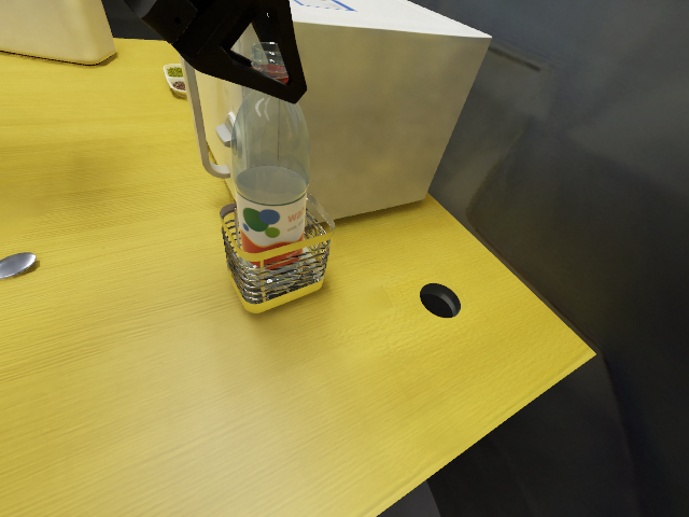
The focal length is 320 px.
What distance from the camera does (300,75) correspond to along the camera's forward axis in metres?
0.213

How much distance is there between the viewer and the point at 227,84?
323 mm

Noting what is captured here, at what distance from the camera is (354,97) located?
33.9cm

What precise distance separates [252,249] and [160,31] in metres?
0.192

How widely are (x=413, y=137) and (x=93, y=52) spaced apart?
76.0cm

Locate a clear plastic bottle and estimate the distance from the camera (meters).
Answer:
(258, 187), 0.249 meters

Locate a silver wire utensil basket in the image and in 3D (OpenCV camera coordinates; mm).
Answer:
[258,302], at (-98, 48, 364)

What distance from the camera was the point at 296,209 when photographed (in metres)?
0.279

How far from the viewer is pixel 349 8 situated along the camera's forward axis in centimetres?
33.2

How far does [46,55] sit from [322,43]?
78.1 cm

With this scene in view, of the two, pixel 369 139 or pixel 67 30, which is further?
pixel 67 30

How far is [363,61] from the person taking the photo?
316mm

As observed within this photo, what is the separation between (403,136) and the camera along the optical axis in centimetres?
41.2

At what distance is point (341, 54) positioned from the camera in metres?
0.300

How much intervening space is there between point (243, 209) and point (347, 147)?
16.8 cm

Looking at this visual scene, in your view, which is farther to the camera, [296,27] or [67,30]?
[67,30]

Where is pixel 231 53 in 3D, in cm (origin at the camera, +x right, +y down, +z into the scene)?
(-7.5, -13.8, 21.1)

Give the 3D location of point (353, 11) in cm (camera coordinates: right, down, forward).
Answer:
(1.0, -25.6, 32.3)

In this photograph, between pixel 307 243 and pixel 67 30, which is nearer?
pixel 307 243
